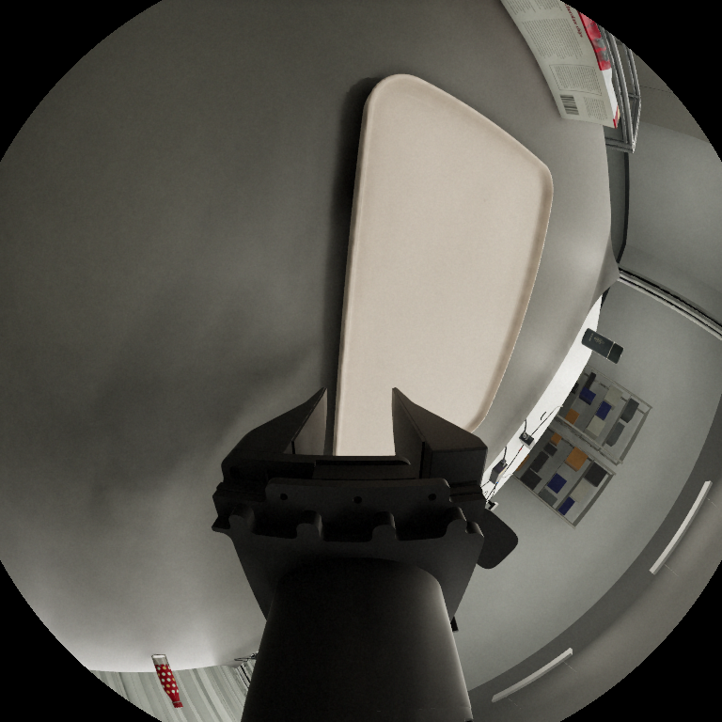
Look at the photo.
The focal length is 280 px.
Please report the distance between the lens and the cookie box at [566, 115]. approx. 200 millimetres
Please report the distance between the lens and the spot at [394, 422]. approx. 150 millimetres
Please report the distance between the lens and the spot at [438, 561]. approx. 67 millimetres
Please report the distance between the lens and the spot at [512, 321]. approx. 329 millimetres
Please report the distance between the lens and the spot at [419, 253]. approx. 194 millimetres
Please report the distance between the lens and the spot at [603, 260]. approx. 563 millimetres
